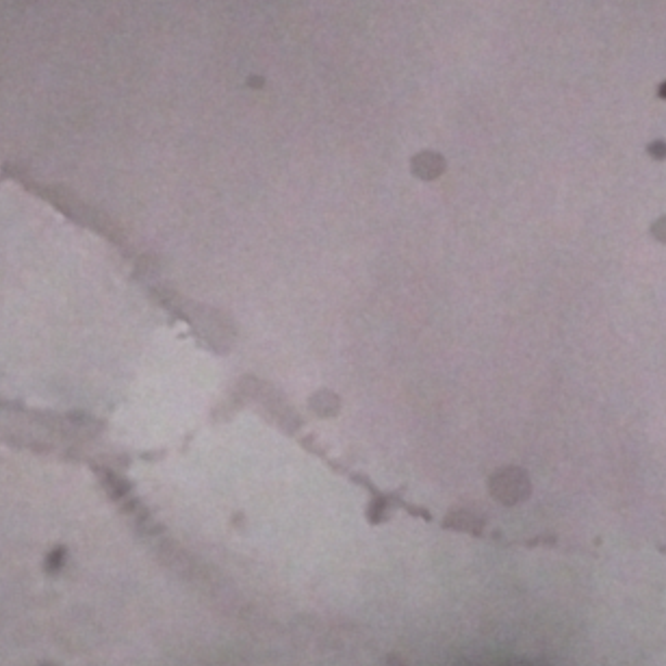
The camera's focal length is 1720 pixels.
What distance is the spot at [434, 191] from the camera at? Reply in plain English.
Depth: 170 millimetres.
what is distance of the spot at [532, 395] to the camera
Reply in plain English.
Maybe 159 millimetres.
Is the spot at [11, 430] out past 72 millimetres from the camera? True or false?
True.
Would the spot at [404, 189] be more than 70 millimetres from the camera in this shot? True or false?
True.
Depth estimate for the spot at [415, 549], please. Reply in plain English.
Estimated at 153 millimetres.
